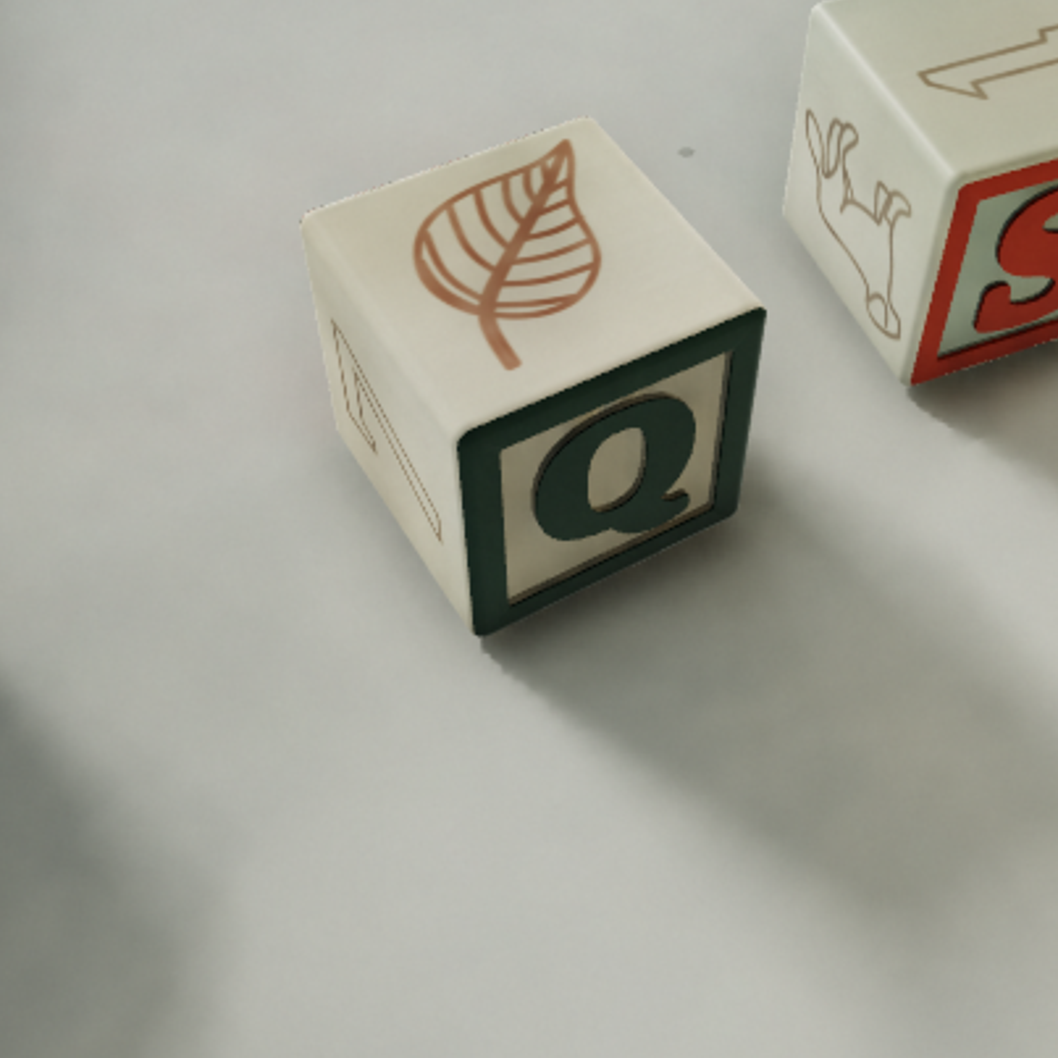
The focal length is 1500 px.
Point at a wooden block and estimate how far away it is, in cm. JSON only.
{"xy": [550, 397], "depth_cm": 12.1}
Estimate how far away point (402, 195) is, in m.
0.13
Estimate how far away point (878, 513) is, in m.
0.16
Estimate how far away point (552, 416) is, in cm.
12.2
